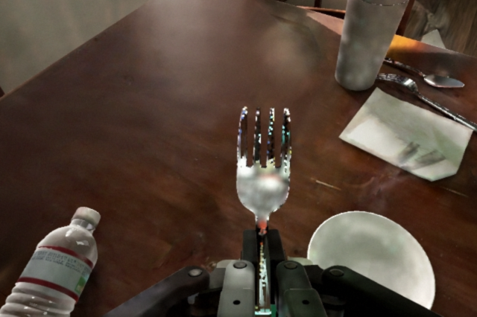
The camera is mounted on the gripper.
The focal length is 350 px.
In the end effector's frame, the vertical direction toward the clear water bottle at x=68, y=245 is down.
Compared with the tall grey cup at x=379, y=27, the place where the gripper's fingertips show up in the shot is lower.
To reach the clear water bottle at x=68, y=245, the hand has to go left.
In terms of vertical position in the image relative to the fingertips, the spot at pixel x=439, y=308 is further down.
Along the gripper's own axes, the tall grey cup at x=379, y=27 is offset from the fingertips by 19.3 cm to the right, 16.5 cm up and 37.1 cm forward.
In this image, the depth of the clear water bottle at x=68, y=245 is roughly 37.9 cm.
